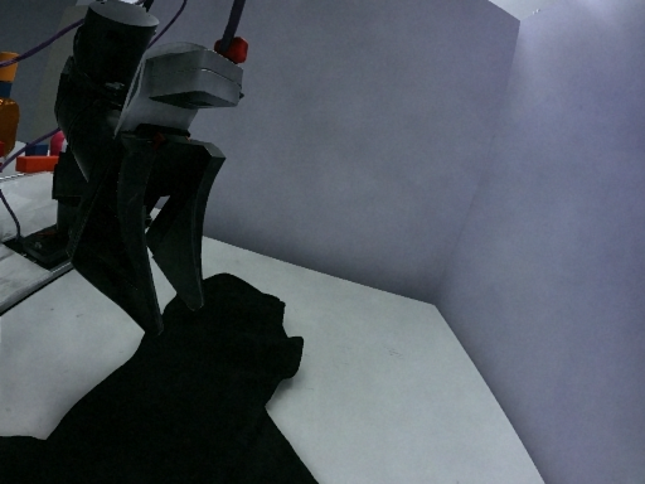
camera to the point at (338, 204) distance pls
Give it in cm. 70.4 centimeters
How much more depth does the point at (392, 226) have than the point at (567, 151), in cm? 32.6 centimeters
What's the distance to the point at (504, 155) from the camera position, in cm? 59.8 centimeters
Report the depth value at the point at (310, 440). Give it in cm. 26.2 centimeters
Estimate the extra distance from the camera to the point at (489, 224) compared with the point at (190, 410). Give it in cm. 37.5 centimeters
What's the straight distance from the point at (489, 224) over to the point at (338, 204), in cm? 35.2 centimeters
